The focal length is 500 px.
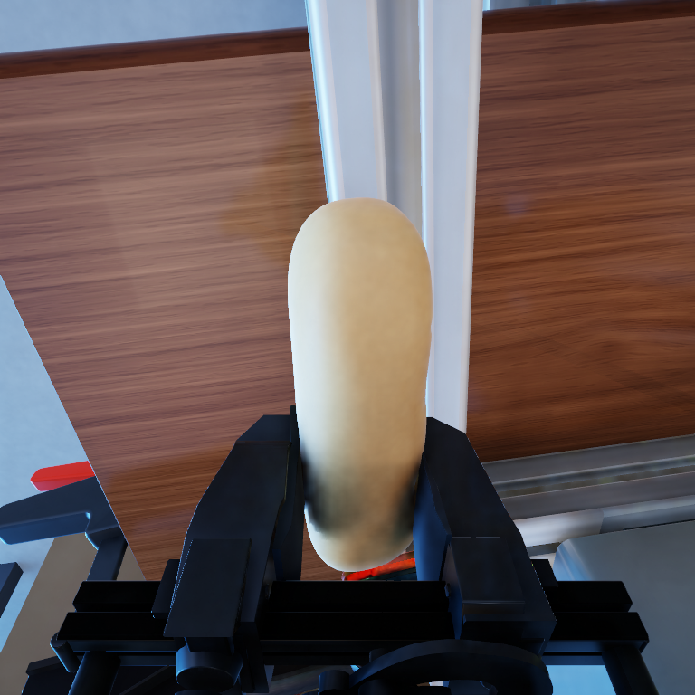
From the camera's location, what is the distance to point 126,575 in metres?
0.434

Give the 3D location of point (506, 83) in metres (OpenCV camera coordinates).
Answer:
(0.050, -0.083, 0.157)

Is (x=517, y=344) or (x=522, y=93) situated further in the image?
(x=517, y=344)

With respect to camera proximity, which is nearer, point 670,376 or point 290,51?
point 290,51

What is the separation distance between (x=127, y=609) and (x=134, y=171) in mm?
128

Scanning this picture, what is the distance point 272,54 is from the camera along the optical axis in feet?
0.480

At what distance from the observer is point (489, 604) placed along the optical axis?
0.077 meters

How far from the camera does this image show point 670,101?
16.5 centimetres

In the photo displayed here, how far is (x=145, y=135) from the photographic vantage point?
0.154 m

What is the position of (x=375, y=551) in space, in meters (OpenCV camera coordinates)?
(0.007, 0.048, 0.118)

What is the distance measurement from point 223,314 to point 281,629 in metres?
0.125

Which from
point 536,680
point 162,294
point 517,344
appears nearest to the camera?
point 536,680

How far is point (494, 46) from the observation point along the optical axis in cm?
15.1

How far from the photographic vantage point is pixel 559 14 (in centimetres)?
15.0

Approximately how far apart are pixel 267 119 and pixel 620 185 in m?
0.125

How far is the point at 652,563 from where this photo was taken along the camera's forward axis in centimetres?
19.8

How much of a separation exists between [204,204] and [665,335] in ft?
0.640
